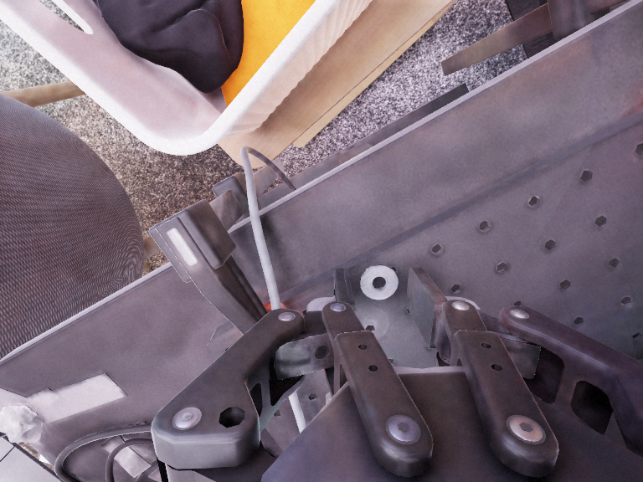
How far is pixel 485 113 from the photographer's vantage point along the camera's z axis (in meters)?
0.164

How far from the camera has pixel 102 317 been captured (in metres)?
0.201

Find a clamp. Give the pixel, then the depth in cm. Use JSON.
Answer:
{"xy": [192, 233], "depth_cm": 13.8}

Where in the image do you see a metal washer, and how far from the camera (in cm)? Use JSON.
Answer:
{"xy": [392, 278], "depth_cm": 17.6}

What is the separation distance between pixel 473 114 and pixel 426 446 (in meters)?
0.150

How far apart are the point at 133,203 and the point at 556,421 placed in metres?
1.138

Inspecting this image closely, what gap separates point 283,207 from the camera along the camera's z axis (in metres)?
0.179

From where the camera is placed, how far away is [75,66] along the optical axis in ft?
0.469

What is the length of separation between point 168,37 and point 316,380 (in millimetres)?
231

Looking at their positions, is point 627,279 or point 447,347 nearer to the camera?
point 447,347

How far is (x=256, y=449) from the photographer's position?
79 millimetres

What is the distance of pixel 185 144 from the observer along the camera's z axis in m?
0.152

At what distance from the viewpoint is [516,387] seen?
0.080 meters

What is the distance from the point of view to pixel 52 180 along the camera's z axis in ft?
1.386

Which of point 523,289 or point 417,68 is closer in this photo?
point 523,289

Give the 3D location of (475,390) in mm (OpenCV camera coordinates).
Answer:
(38, 37, 84)

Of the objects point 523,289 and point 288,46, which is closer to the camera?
point 288,46

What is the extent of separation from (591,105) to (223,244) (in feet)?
0.606

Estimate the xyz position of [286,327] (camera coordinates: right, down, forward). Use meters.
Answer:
(-0.011, 0.029, 0.113)
